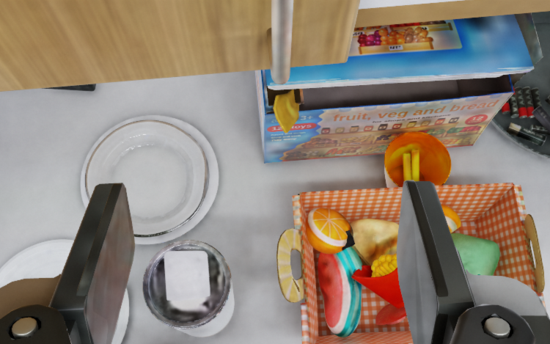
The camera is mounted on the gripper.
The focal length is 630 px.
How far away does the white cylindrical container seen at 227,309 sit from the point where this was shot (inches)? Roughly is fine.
26 in
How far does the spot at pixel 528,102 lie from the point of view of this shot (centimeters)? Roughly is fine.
86 cm
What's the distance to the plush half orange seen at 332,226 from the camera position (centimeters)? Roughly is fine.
73 cm
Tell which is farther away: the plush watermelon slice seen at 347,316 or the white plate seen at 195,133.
the white plate
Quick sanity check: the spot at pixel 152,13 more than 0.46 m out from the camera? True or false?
false
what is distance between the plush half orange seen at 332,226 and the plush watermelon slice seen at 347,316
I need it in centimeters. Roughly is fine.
10 cm
